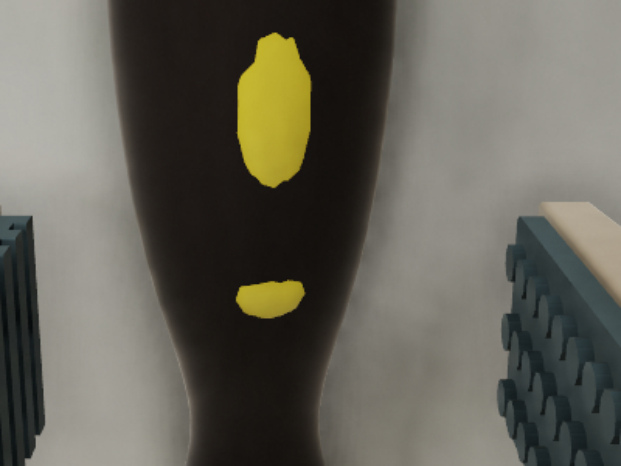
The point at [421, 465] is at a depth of 13.5 cm.
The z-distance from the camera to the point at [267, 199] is 9.0 cm.
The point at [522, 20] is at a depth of 10.8 cm.
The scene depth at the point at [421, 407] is 13.0 cm.
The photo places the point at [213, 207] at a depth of 9.1 cm.
